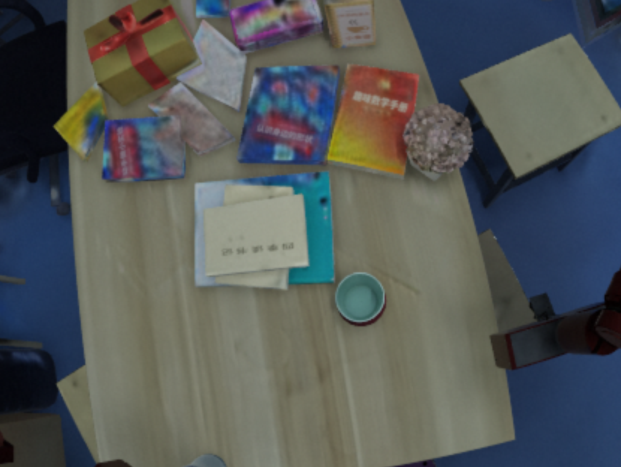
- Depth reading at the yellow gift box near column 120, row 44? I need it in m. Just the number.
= 0.937
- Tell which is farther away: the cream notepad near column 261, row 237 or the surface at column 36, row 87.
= surface at column 36, row 87
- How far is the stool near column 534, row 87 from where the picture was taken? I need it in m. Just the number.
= 1.226
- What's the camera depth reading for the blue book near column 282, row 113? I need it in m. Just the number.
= 0.970
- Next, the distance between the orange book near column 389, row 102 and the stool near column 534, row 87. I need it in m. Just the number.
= 0.541
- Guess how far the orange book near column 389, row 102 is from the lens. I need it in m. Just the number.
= 0.946
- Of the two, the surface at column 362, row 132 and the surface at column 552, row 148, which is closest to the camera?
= surface at column 362, row 132
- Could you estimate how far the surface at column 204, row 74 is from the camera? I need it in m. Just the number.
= 1.028
